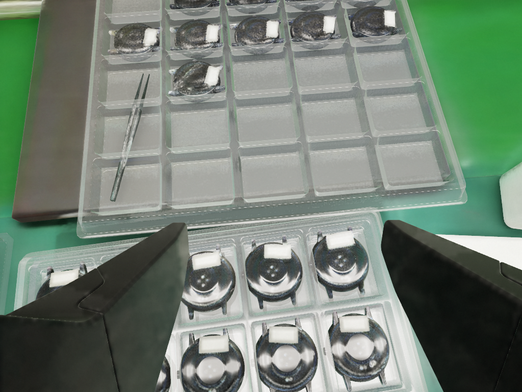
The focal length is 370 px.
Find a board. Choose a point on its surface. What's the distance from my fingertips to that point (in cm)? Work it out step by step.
Where the fingertips would meet: pixel (285, 237), depth ≈ 11.2 cm
Board: pixel (45, 156), depth ≈ 33.1 cm
Forward = object depth - fingertip depth = 33.1 - 11.2 = 21.9 cm
Right of the fingertips ≈ -20.3 cm
Down from the fingertips ≈ -4.8 cm
Distance = √(forward² + right² + down²) = √(21.9² + (-20.3)² + (-4.8)²) = 30.2 cm
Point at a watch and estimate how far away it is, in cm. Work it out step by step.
Position in the image: (293, 348)
Opposite edges: (256, 354), (317, 354)
Size in the image = 317 - 256 = 61 px
Physical size ≈ 4.3 cm
Depth = focal length × physical size / size in the image = 370 × 4.3 / 61 = 26.1 cm
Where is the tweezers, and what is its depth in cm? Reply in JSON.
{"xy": [126, 148], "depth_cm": 32.5}
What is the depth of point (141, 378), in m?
0.075
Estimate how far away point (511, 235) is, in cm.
32.3
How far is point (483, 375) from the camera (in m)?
0.071
